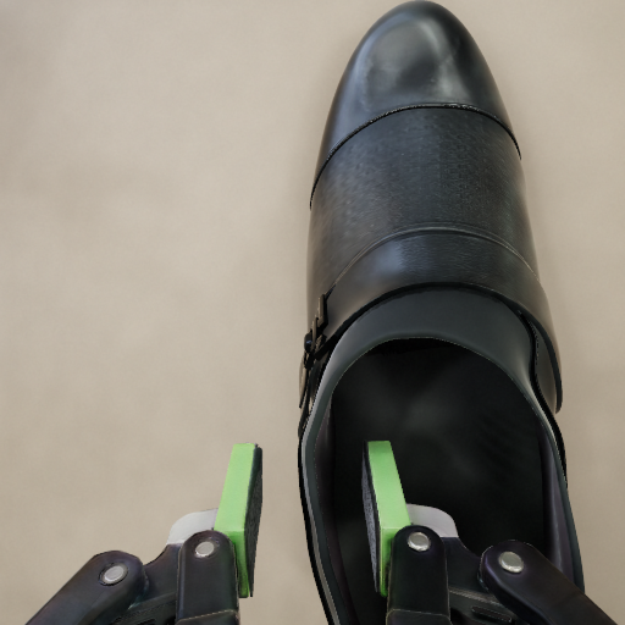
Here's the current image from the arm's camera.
Can you tell me whether the spot at pixel (x=199, y=571) or the spot at pixel (x=270, y=424) is closer to the camera?
the spot at pixel (x=199, y=571)
Distance to the spot at pixel (x=209, y=267) exceeds distance to the spot at pixel (x=438, y=481) by how much (cm)?
7.8 cm
Distance of the spot at pixel (x=103, y=178) relative to the spot at pixel (x=199, y=571) (cm)?
24.2 cm
Work out how far the spot at pixel (x=72, y=11) is from the camera's viewpoint. (in cm)
31.4 cm
what depth is the spot at pixel (x=93, y=233) at
(in cm)
28.2 cm
